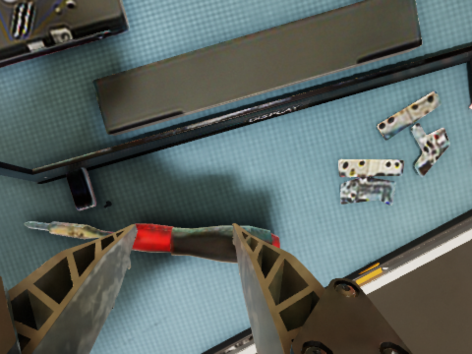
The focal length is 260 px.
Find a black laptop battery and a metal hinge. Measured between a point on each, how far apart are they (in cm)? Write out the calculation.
Black laptop battery: at (249, 76), depth ≈ 16.3 cm
Metal hinge: at (409, 117), depth ≈ 17.3 cm
Offset in the image plane ≈ 11.2 cm
Depth offset = 17.3 − 16.3 = 1.0 cm
Total distance = √(offset in the image plane² + depth offset²) = √(11.2² + 1.0²) = 11.2 cm
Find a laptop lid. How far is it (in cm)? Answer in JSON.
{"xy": [436, 232], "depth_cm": 17.9}
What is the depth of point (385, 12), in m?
0.159
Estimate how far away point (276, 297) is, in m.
0.089
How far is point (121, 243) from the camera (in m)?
0.106
